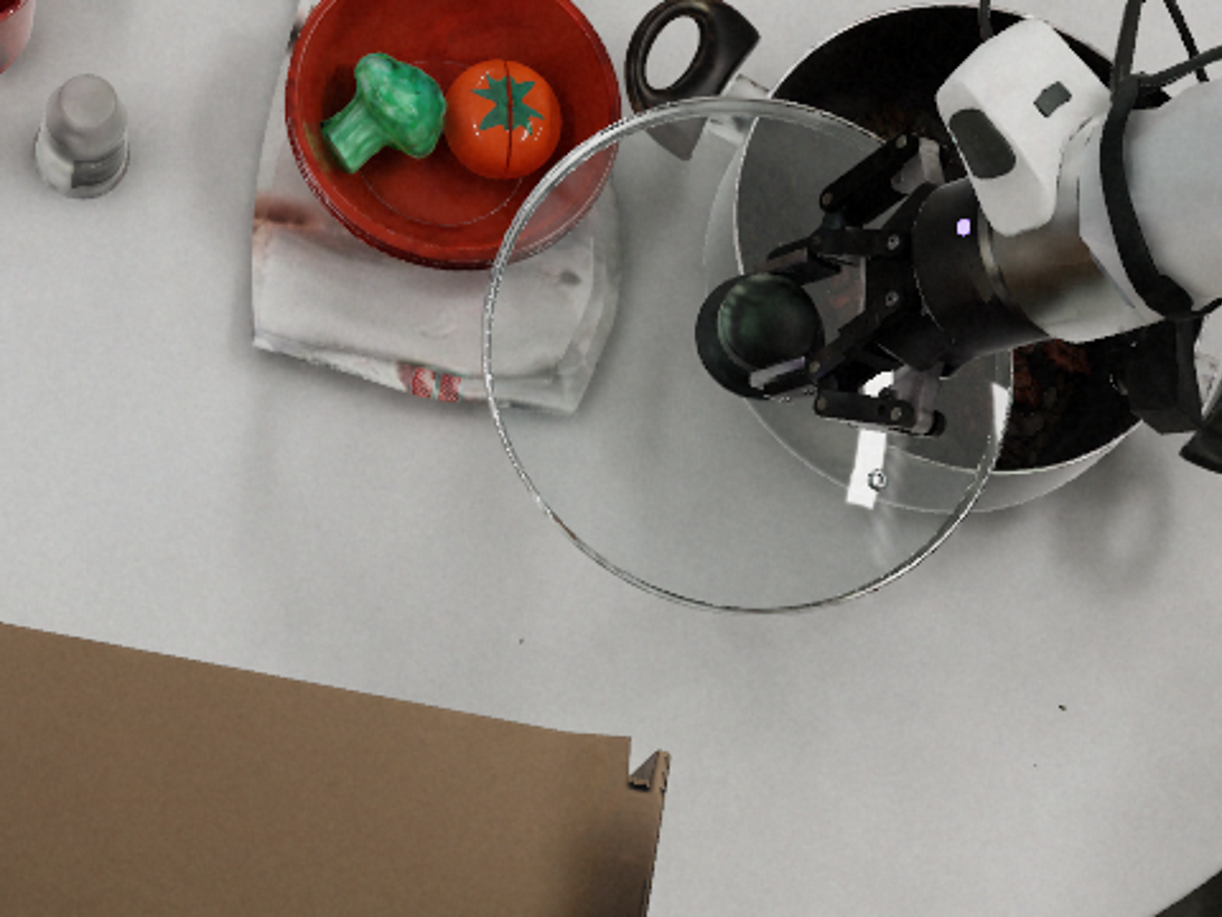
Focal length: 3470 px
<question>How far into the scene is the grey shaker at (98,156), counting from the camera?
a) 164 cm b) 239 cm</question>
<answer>a</answer>
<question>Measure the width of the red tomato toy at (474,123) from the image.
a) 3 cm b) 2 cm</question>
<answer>a</answer>
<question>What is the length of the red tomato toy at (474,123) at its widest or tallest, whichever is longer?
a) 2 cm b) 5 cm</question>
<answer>b</answer>
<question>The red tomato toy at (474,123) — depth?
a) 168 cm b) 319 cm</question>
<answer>a</answer>
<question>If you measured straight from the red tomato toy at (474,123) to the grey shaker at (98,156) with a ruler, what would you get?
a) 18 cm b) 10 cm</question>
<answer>a</answer>
